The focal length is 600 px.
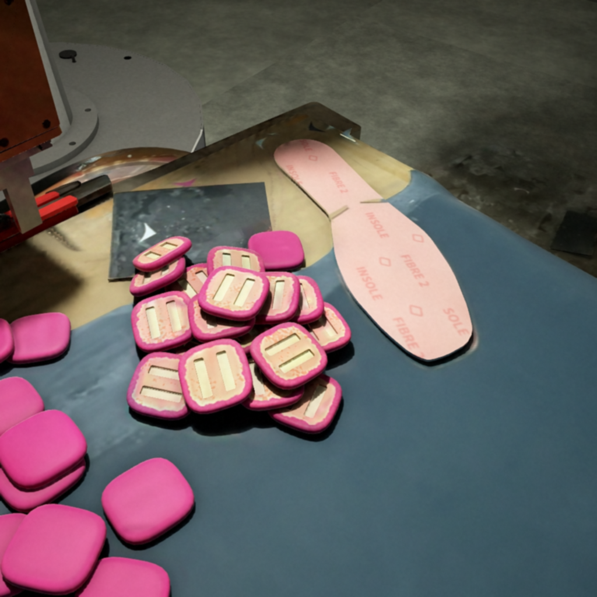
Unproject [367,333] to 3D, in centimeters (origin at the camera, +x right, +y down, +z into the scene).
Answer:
(4.5, 2.3, 39.3)

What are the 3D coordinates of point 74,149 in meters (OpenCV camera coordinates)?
(-0.292, -0.194, 0.783)

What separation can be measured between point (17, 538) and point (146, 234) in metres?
0.240

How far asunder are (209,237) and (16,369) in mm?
163

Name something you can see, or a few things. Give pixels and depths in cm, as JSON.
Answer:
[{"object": "pale pink insole", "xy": [390, 295], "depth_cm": 41.1}]

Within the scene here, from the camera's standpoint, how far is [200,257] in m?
0.436

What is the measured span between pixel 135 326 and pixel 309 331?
107 mm

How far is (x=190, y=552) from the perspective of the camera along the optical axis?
11.31 inches

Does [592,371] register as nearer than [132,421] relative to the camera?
No

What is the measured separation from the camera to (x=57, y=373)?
0.360 metres

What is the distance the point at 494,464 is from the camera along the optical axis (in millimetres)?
331

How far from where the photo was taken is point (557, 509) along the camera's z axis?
31.4cm

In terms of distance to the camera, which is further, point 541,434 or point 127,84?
point 127,84

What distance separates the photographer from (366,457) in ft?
1.085

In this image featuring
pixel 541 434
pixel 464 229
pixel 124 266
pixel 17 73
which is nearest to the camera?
pixel 17 73

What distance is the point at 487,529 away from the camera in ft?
1.003

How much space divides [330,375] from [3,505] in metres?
0.188

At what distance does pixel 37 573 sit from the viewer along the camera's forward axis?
0.261 meters
